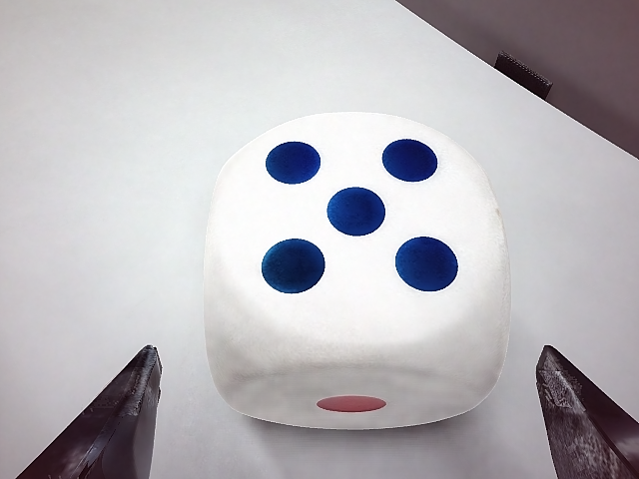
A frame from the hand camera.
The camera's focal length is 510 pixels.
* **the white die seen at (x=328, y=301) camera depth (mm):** 122
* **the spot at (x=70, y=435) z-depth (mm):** 92
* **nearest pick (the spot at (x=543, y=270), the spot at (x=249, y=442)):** spot at (x=249, y=442)
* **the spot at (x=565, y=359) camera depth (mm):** 111
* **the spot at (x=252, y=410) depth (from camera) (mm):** 158
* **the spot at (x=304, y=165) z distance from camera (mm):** 145
